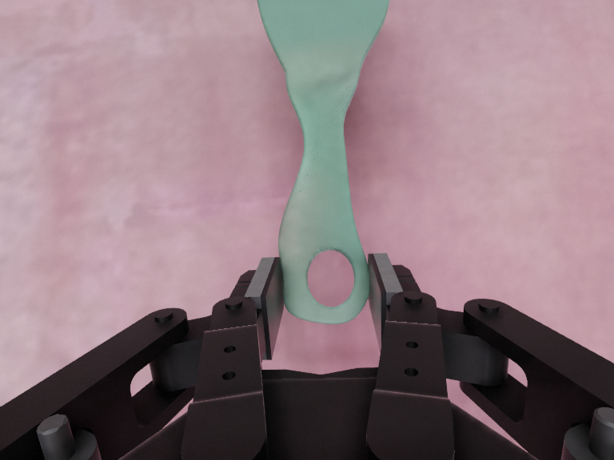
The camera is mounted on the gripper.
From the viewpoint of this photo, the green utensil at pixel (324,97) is 16.9 centimetres away.
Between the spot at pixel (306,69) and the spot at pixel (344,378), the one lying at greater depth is the spot at pixel (306,69).
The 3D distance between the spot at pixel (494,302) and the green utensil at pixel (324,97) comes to 10.6 centimetres.
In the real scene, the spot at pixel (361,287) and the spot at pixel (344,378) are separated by 6.9 centimetres, point to point.
